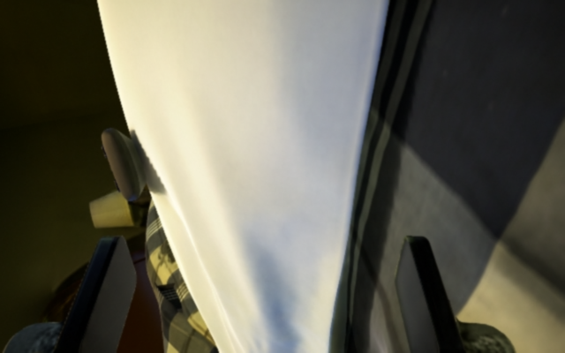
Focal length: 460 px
How far is the surface at 203,299 to the surface at 208,90? (Unit: millimeters)
Answer: Just about 234 mm.
What's the depth to the surface at 208,90? (Unit: millimeters)
Answer: I'd estimate 192 mm.
Hey, which is nearer the camera, the surface at 480,350 or the surface at 396,164?
Answer: The surface at 480,350 is closer to the camera.
